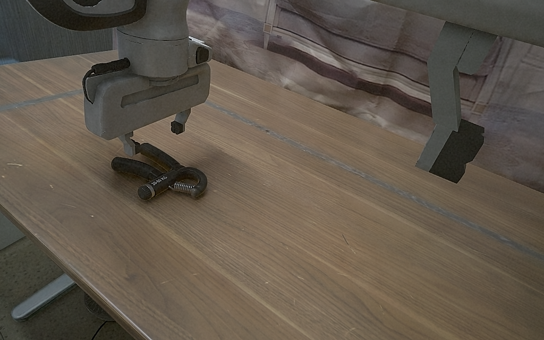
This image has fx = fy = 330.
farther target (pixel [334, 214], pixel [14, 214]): pixel [334, 214]
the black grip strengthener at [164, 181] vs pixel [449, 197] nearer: the black grip strengthener at [164, 181]
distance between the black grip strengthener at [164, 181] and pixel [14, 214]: 0.19 metres
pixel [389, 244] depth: 0.50 metres
